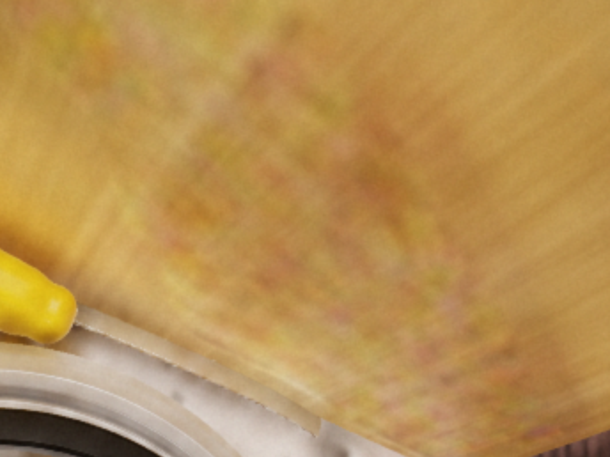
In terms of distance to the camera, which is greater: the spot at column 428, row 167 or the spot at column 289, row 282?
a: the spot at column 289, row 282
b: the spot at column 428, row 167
a
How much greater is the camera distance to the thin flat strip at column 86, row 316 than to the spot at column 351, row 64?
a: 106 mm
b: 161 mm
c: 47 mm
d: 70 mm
c
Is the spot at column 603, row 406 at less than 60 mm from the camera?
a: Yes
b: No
b
